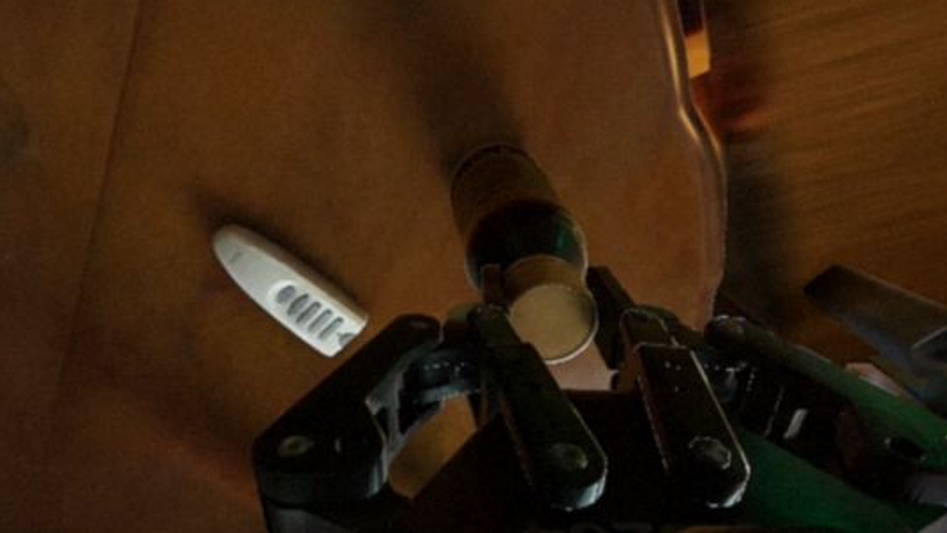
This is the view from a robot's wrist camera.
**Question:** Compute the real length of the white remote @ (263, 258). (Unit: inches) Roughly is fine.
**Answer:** 5 in

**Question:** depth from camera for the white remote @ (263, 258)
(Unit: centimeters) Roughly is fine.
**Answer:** 34 cm

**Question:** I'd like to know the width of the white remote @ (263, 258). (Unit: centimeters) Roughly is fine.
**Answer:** 5 cm

